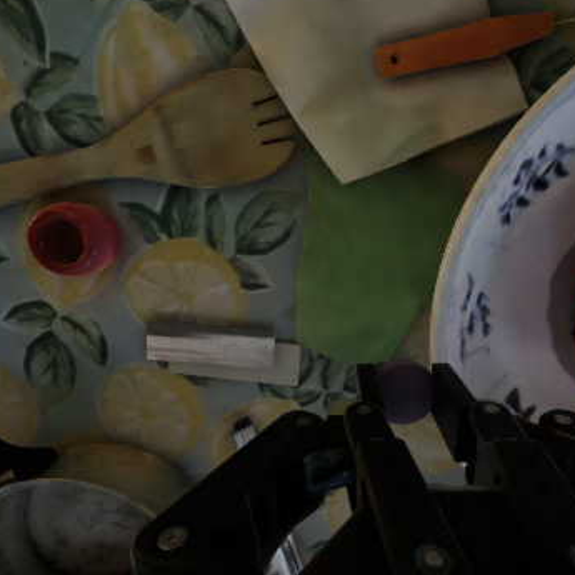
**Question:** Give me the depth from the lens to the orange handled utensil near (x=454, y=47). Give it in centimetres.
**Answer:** The depth is 23.2cm.

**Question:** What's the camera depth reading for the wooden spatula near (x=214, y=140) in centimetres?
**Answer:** It's 26.1cm away.

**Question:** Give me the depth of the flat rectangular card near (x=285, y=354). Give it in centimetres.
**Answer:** The camera is 28.8cm from the flat rectangular card near (x=285, y=354).

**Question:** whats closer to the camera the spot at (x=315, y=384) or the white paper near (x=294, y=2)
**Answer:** Should be the white paper near (x=294, y=2).

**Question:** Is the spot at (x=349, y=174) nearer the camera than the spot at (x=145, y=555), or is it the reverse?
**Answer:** The spot at (x=145, y=555) is nearer the lens.

